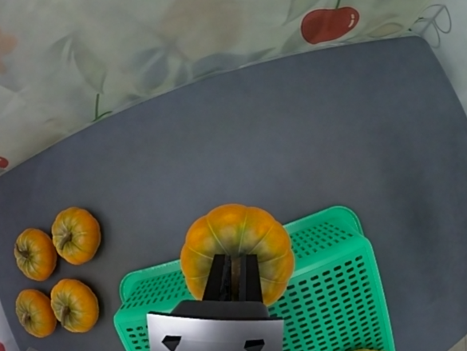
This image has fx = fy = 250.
the orange pumpkin seen at [33, 301] horizontal offset from tool tip: left 31.6 cm
left or right from the gripper to the green plastic basket seen at [339, 220]: right
the orange pumpkin seen at [33, 301] distance along gripper axis: 7.4 cm
the green plastic basket seen at [339, 220] ahead of fingertips along the approach axis: 15.8 cm
gripper-frame up/down to the orange pumpkin seen at [33, 301]: down 15.4 cm
